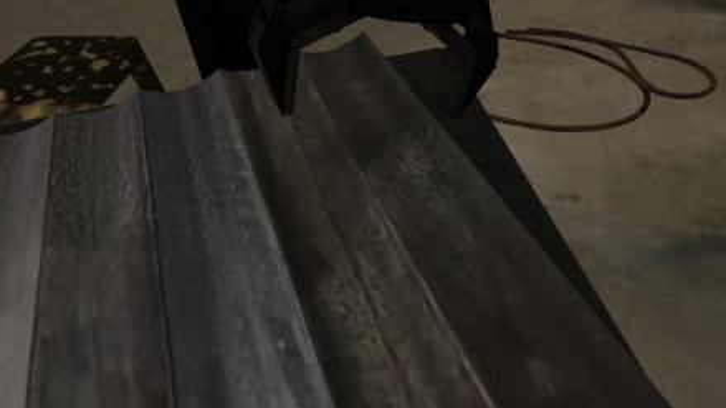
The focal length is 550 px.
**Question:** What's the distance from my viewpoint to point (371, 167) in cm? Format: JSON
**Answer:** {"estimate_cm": 32.9}

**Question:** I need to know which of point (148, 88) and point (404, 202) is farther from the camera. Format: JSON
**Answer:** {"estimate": "point (148, 88)"}

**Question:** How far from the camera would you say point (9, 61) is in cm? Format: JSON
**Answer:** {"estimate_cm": 115.5}

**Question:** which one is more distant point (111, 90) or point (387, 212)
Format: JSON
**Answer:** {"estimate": "point (111, 90)"}

